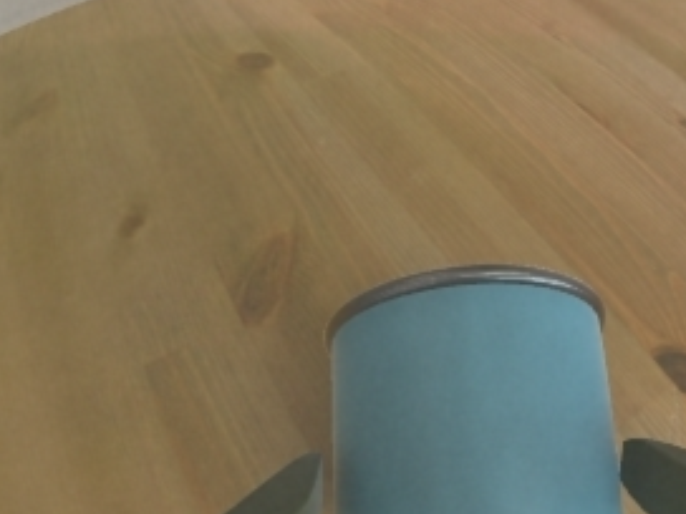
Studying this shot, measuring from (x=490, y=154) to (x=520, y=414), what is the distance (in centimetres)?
19.5

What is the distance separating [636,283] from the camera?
23.6 centimetres

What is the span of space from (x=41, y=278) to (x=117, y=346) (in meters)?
0.062

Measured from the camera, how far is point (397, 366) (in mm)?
134

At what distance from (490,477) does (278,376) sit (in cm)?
11.9

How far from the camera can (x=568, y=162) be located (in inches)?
11.16

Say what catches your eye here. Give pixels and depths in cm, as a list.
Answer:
- blue mug [462,369]: 12.6 cm

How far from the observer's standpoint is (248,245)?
10.08 inches

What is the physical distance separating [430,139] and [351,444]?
199mm

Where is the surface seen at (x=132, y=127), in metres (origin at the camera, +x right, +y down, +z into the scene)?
(-0.126, -0.076, 0.311)

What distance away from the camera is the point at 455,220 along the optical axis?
26.1 centimetres

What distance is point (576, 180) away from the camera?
10.85 inches

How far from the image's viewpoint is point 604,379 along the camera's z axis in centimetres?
13.7

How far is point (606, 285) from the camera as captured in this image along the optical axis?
236 millimetres

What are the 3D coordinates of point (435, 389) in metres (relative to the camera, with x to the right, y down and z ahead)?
(0.021, 0.031, 0.126)

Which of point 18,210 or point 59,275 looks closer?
point 59,275

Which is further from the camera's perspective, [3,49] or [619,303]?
[3,49]
